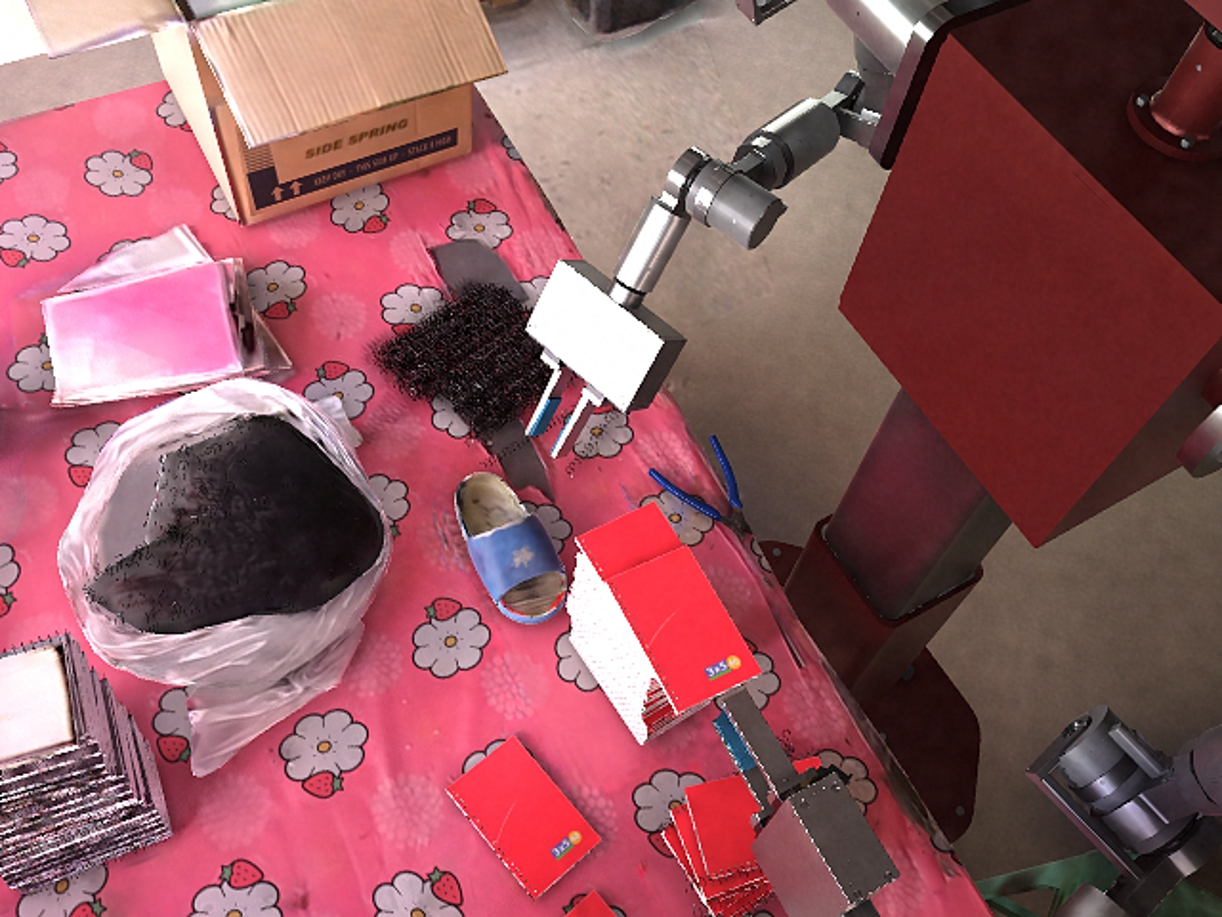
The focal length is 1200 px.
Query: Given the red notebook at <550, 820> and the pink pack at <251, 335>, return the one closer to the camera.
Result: red notebook
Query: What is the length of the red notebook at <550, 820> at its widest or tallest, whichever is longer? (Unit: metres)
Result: 0.130
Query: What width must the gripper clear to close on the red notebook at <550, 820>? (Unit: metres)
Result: 0.078
